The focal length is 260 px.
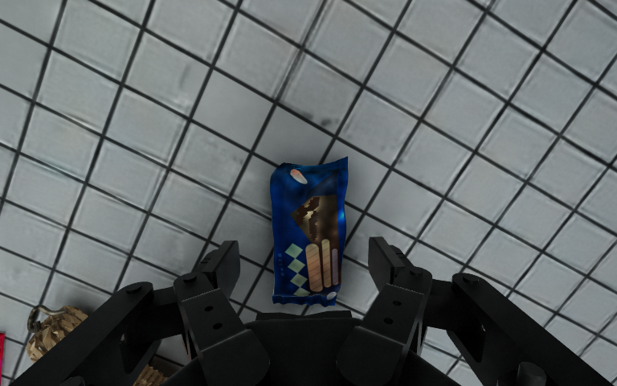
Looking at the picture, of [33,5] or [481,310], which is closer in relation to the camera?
[481,310]

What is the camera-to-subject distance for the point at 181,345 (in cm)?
21.3

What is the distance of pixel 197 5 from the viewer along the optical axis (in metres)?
0.161

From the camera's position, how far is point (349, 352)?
0.058 metres

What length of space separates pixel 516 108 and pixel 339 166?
0.130 m

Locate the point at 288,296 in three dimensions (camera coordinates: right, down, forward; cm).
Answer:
(-1.5, 7.4, 18.6)

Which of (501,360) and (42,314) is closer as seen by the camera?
(501,360)

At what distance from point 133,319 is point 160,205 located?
0.117 metres

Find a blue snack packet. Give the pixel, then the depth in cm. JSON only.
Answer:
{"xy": [314, 207], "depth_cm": 17.0}

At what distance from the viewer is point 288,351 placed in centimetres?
6.9

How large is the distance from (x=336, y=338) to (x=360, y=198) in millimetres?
126

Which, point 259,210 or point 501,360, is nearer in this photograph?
point 501,360

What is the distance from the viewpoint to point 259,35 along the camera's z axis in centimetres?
16.5

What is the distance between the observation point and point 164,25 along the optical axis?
16.3cm

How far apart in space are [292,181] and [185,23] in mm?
119

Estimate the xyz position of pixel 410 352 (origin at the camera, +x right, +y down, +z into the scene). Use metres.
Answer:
(0.027, 0.042, 0.069)

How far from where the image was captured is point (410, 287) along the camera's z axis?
95mm

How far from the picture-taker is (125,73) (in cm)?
16.8
